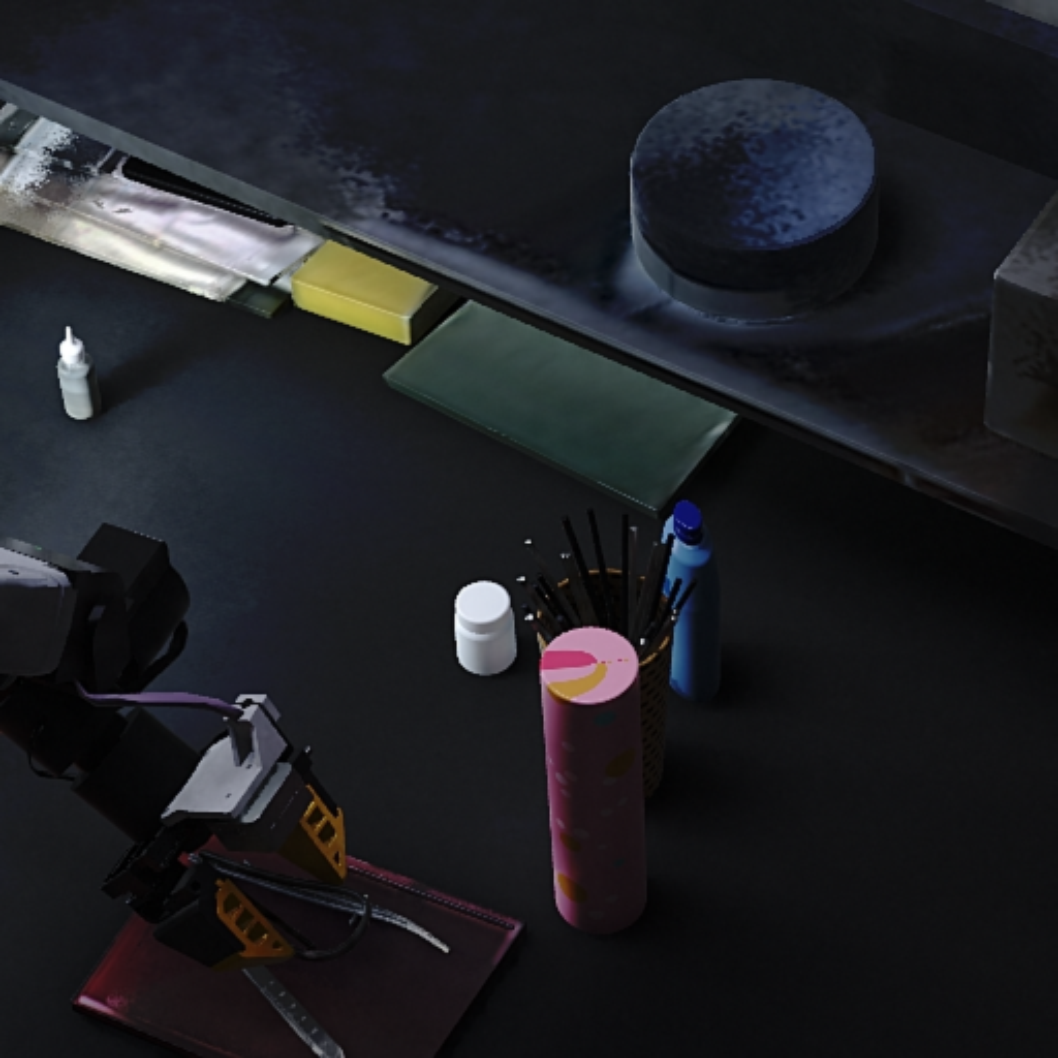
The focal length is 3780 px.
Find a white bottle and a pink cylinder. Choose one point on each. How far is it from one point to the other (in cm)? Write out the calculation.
White bottle: at (472, 647), depth ≈ 215.1 cm
Pink cylinder: at (600, 771), depth ≈ 193.7 cm
Difference in the image plane ≈ 8.9 cm
Depth difference = 215.1 - 193.7 = 21.4 cm
Straight-line distance = √(difference in the image plane² + depth difference²) = √(8.9² + 21.4²) = 23.2 cm
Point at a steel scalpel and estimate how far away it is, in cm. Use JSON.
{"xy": [271, 992], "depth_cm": 201.9}
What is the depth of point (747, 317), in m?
2.106
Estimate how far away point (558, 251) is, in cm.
215.4
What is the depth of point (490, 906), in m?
2.064
